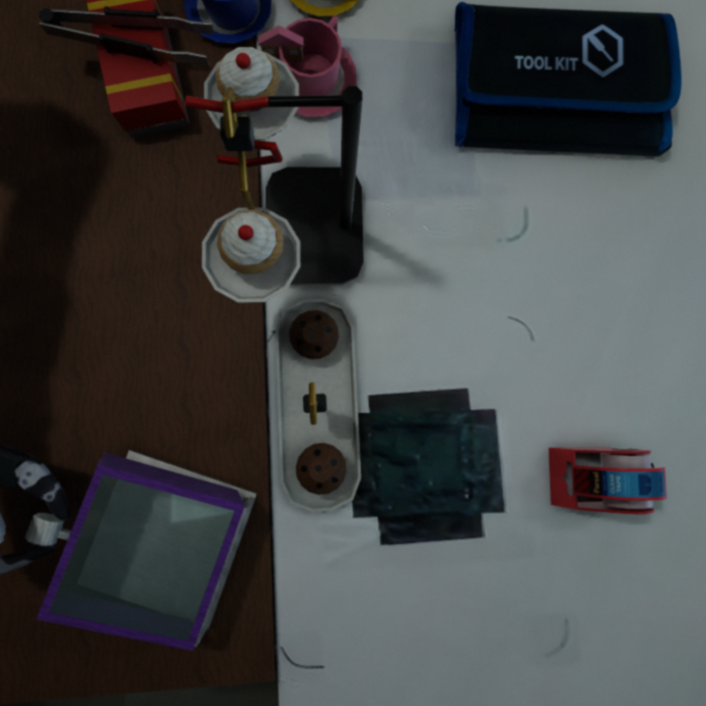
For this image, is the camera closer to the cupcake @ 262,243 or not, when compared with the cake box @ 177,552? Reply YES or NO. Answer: YES
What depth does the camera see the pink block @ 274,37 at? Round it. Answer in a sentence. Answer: In camera coordinates, the pink block @ 274,37 has a depth of 59 centimeters.
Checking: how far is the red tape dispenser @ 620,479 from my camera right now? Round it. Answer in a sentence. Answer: From where the picture was taken, the red tape dispenser @ 620,479 is about 57 centimeters away.
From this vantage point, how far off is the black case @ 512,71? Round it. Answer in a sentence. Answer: The black case @ 512,71 has a depth from the camera of 62 centimeters.
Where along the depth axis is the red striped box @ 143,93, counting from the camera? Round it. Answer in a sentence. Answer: Looking through the camera, the red striped box @ 143,93 is about 59 centimeters away.
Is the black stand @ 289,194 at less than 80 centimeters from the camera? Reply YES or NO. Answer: YES
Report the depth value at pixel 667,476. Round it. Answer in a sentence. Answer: Pixel 667,476 appears at a camera distance of 64 centimeters.
